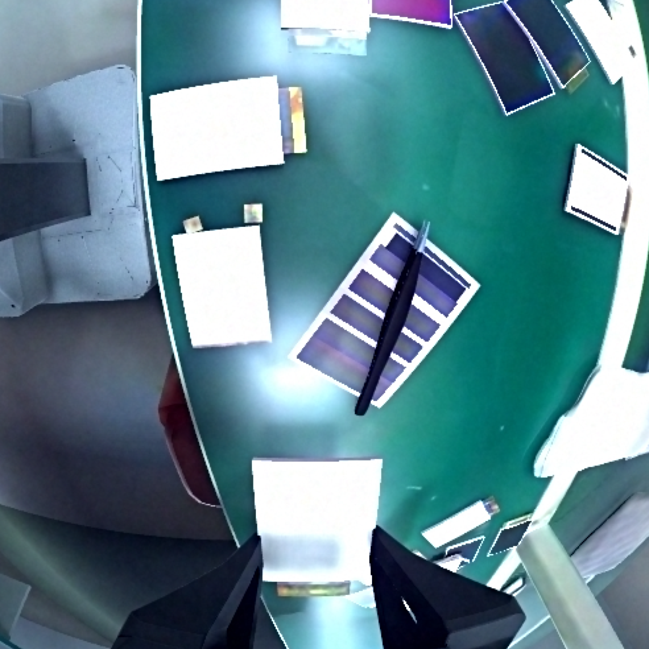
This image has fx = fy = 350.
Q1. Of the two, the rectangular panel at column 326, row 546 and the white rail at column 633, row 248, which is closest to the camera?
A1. rectangular panel

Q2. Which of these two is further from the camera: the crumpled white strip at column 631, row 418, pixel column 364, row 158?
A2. crumpled white strip at column 631, row 418

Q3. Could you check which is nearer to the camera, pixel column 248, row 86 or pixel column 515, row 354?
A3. pixel column 248, row 86

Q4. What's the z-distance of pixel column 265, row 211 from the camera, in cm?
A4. 16.3

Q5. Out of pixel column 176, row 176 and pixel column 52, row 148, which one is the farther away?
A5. pixel column 52, row 148

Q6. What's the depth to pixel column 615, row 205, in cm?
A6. 17.6

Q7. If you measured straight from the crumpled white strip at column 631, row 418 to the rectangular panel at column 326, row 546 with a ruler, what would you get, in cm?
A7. 32.6

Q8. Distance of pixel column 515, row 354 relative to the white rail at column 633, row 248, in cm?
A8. 13.8

